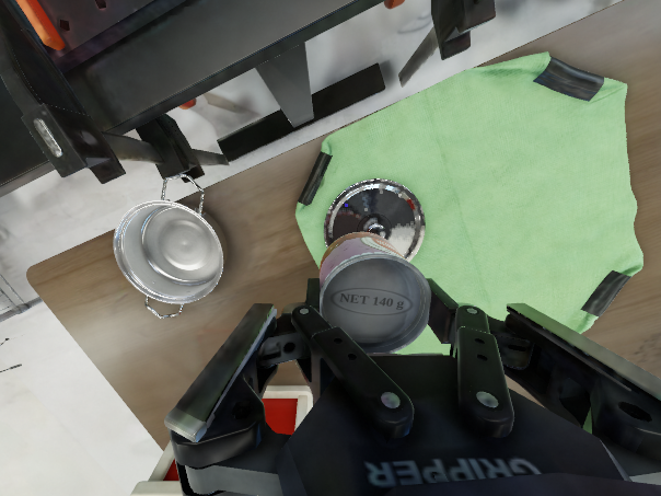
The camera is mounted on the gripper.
Question: which direction should the robot hand go, and how much, to face the silver pot at pixel (176, 238) straight on
Answer in a sentence.
Answer: Shift it 175 mm left and 8 mm up.

Question: Which way is the green cloth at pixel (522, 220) from the fingertips, left or right, and how far? Tell me briefly.
Answer: 164 mm right, roughly.

Question: Depth reading at the silver pot at pixel (176, 238)? Tell me briefly.
Answer: Around 255 mm.

Question: Does the hand have to go higher or lower in its camera image to point at the green cloth? Answer in a sentence.
Answer: The answer is up.

Question: Forward gap along the tool axis between gripper tips and the green cloth? Tell me briefly.
Answer: Still 89 mm.

